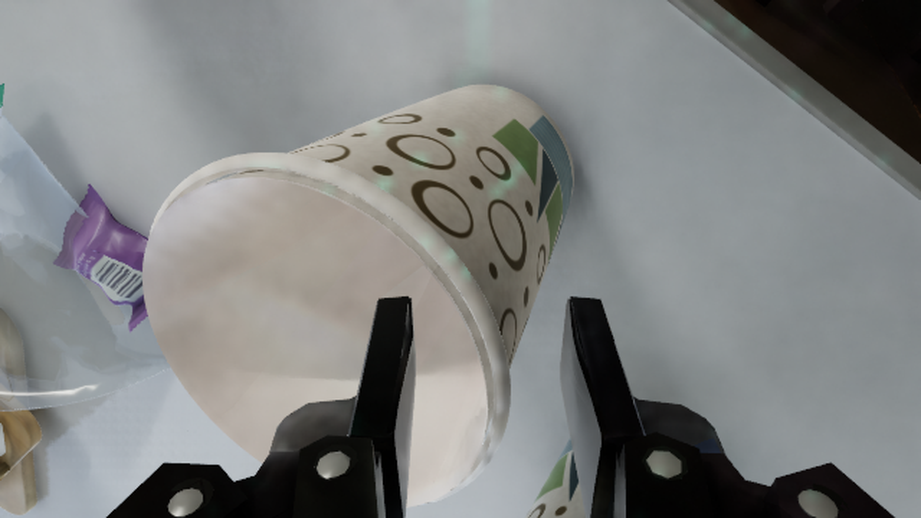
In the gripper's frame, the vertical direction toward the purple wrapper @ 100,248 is down.
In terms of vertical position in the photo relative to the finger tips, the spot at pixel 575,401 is further down.
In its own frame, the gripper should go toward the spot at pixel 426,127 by 1.4 cm to the left and 2.7 cm up.
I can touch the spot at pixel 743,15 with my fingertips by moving 9.9 cm to the right, 3.1 cm up and 15.2 cm forward.
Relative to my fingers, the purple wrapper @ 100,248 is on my left.
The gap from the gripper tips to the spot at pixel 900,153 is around 15.8 cm.
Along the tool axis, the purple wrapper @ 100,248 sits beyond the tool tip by 16.6 cm.
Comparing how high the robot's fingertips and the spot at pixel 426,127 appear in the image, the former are lower.
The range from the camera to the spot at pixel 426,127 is 16.2 cm.
